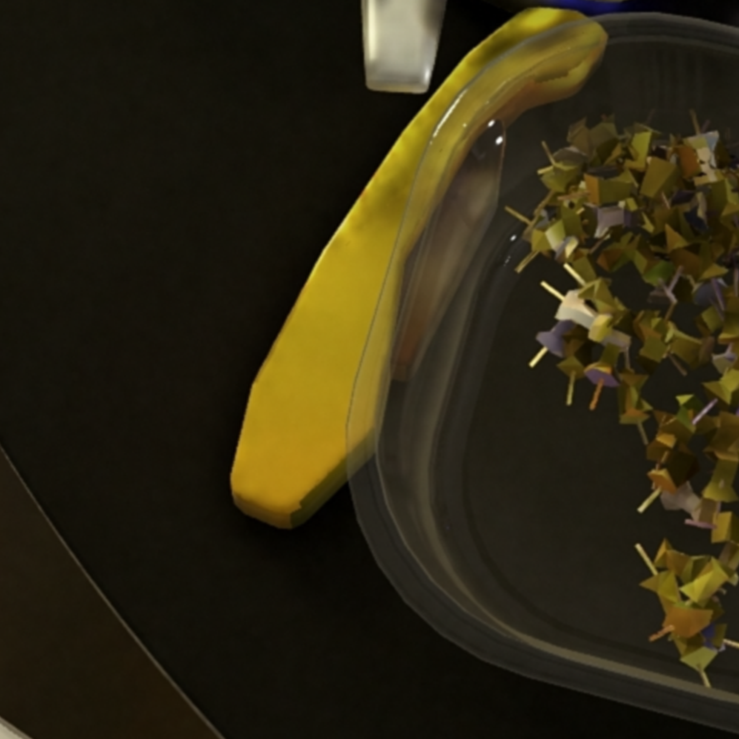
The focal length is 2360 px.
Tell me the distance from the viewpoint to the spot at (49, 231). Depth: 24.8 in.
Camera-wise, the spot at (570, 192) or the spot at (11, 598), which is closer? The spot at (570, 192) is closer to the camera.
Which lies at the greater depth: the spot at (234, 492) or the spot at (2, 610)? The spot at (2, 610) is deeper.
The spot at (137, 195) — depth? The spot at (137, 195) sits about 24.9 in away.
